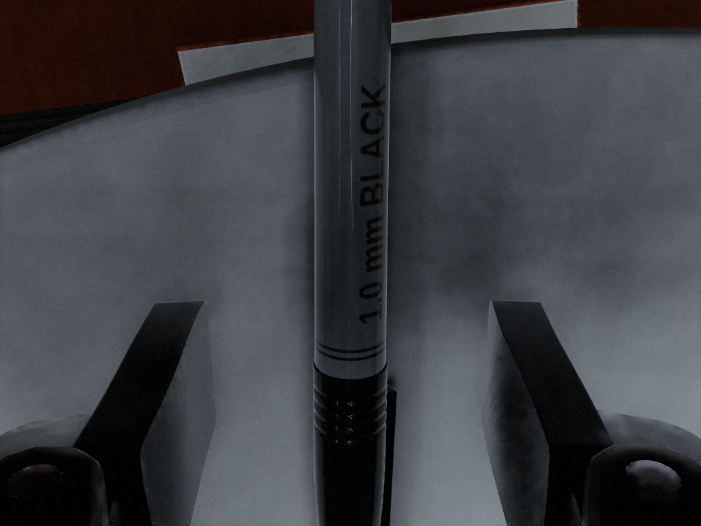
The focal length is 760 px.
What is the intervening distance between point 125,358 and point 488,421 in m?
0.050

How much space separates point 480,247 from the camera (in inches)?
5.15

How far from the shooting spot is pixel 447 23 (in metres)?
0.814

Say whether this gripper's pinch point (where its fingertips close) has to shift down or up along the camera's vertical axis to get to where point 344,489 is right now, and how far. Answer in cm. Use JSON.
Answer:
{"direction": "down", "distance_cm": 2.6}

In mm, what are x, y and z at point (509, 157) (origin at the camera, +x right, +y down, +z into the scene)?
(26, -17, 125)

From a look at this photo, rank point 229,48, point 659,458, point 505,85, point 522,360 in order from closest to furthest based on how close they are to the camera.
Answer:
point 659,458
point 522,360
point 505,85
point 229,48

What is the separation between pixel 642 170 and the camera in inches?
4.94

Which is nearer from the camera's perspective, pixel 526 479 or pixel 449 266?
pixel 526 479

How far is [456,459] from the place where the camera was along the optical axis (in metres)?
0.148

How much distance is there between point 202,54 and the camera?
2.721ft

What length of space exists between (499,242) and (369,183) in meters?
0.029

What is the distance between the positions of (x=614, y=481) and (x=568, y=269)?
0.069 meters

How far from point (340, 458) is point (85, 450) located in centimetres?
6.2

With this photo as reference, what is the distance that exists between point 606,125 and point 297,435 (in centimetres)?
7.9

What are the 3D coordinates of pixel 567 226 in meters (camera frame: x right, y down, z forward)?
(0.037, -0.006, 0.129)

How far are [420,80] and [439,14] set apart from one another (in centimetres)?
73.5

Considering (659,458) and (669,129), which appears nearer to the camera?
(659,458)

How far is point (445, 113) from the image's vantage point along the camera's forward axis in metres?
0.122

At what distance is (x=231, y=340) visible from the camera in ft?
0.452

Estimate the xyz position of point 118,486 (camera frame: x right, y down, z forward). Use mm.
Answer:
(-23, 22, 76)

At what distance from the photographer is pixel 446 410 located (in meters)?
0.143

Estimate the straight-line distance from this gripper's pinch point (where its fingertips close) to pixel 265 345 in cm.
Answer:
2.7

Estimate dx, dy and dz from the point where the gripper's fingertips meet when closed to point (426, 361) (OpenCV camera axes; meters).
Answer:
(0.014, 0.004, 0.024)

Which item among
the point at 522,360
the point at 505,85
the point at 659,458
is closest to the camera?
the point at 659,458

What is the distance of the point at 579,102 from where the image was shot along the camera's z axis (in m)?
0.121

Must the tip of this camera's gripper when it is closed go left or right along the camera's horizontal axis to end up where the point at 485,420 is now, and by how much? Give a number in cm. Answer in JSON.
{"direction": "right", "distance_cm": 2.1}

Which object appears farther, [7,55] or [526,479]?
[7,55]
